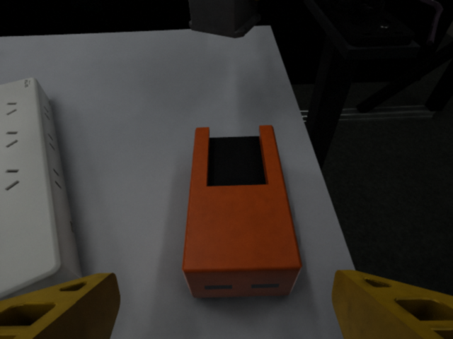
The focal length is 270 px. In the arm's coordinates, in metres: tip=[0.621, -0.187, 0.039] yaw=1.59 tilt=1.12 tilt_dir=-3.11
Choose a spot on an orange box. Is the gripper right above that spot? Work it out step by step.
Orange box: pixel (224, 200)
Spot straight below the gripper: (229, 325)
Offset right in the image ≈ 0.000 m
Offset up in the image ≈ 0.049 m
Image right, in the arm's axes = (cos(yaw), sin(yaw)) = (cos(1.59), sin(1.59)) = (-0.019, 1.000)
Image up, in the arm's axes = (-sin(yaw), cos(yaw)) = (-1.000, -0.019)
Move = offset right × image right + offset up × image up = 0.000 × (-0.019, 1.000) + 0.049 × (-1.000, -0.019) = (-0.049, -0.001) m
Goal = tip + move = (0.621, -0.187) + (-0.049, -0.001) = (0.572, -0.188) m
Length of the move = √((-0.049)² + (-0.001)²) = 0.049 m
Lined up (within 0.02 m)? 0.049 ≥ 0.02, so no
